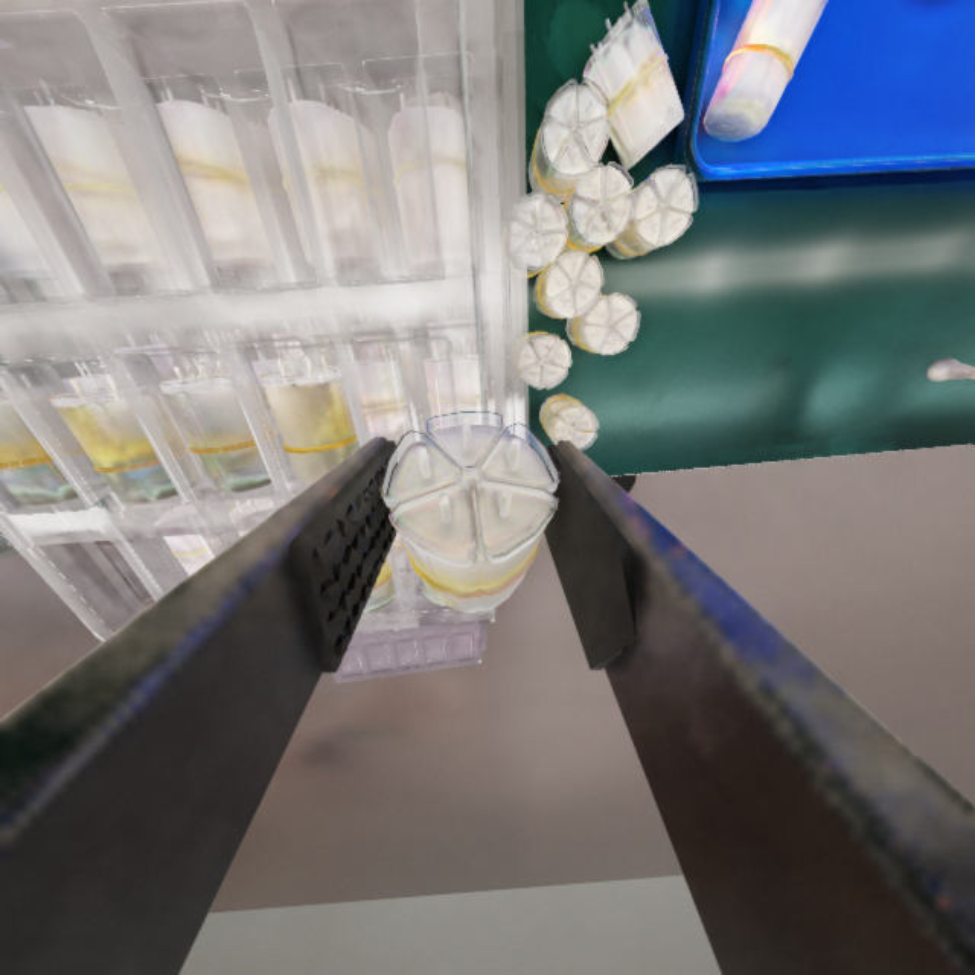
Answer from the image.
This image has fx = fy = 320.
(1) Is the target, the filled clear tray at pixel <515, 238>, left or right of where the fingers are?
(A) right
(B) left
Solution: A
(2) Along the gripper's pointing direction, would the filled clear tray at pixel <515, 238> lie beyond a 3 inches advance?
(A) No
(B) Yes
Solution: B
